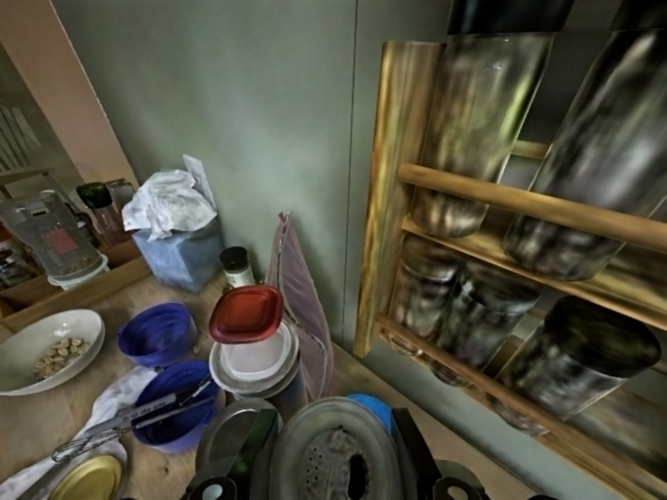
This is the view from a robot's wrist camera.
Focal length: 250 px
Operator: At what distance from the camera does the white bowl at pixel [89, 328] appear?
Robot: Somewhere near 45.8 cm.
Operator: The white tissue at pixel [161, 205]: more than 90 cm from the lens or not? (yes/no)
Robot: no
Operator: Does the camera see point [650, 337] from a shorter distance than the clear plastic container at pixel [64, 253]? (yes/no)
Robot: yes
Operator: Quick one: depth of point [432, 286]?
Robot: I'd say 17.1 cm.
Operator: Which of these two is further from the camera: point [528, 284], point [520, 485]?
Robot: Point [520, 485] is further.
